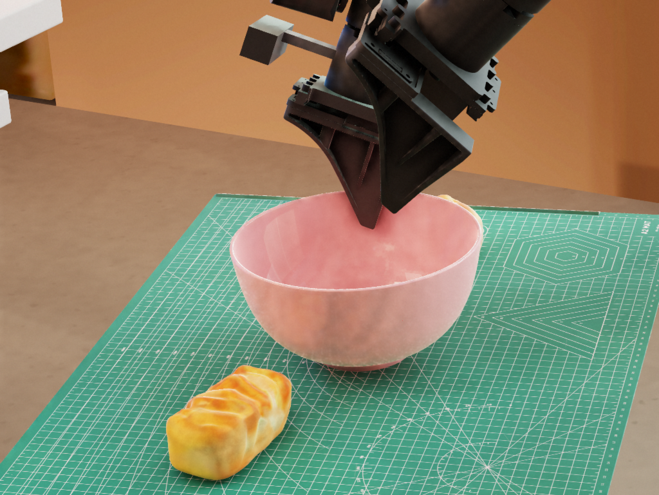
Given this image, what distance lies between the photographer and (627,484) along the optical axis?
2821 millimetres

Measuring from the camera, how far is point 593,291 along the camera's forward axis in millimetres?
1714

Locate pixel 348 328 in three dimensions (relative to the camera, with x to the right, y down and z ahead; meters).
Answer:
(0.014, 0.061, 1.530)

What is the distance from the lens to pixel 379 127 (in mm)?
1289

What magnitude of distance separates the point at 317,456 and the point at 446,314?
15.9 cm

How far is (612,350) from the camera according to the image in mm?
1613

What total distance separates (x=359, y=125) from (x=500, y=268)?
20.9cm

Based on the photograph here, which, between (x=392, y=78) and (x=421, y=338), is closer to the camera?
(x=392, y=78)

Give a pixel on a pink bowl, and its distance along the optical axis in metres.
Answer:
(390, 275), 1.691 metres

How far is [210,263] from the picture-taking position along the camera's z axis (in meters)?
1.816

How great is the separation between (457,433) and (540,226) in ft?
1.264

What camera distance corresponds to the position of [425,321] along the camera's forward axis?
154.6cm

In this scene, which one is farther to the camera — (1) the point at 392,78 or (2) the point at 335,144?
(2) the point at 335,144

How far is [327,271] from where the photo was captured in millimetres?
1694

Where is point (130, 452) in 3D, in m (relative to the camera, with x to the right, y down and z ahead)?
(-0.149, 0.154, 1.511)

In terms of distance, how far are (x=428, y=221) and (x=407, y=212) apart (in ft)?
0.070

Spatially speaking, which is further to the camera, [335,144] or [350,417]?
[335,144]

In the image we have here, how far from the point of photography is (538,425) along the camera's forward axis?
1.511m
